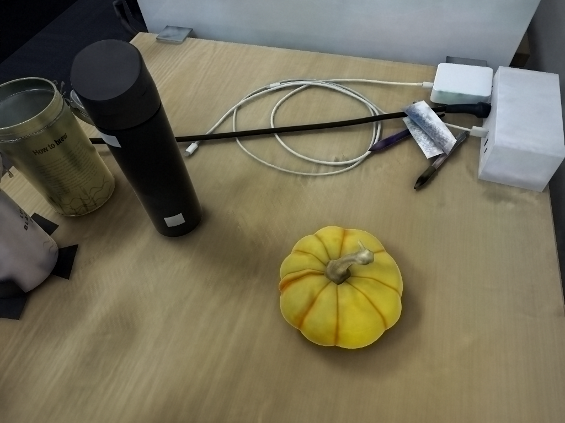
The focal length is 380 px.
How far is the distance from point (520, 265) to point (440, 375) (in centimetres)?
16.5

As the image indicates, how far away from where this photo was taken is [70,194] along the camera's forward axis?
474 mm

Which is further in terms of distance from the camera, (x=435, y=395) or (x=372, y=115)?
(x=372, y=115)

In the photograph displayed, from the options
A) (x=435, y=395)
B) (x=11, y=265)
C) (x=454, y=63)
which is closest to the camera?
(x=435, y=395)

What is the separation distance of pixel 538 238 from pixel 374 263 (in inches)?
9.10

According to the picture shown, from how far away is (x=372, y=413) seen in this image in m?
0.350

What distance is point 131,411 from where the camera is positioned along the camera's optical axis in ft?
1.191

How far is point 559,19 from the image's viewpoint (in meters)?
0.790

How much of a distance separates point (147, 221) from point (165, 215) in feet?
0.239

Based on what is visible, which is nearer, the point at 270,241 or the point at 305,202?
the point at 270,241

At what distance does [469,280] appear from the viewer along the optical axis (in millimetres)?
421

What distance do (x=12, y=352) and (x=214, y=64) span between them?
54.1 cm

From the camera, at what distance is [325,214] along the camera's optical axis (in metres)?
0.485

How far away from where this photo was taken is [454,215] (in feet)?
1.551

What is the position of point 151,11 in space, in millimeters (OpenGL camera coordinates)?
(-267, 407, -767)

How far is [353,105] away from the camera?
1.992 feet

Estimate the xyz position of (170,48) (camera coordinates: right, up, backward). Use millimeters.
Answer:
(-220, 319, -737)
